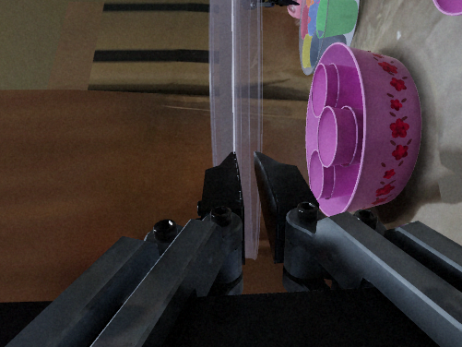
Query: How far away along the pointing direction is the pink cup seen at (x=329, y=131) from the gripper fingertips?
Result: 24.7 centimetres
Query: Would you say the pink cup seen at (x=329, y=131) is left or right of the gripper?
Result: Right
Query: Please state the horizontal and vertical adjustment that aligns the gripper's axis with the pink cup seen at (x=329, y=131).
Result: 14.1 centimetres to the right, 6.7 centimetres down
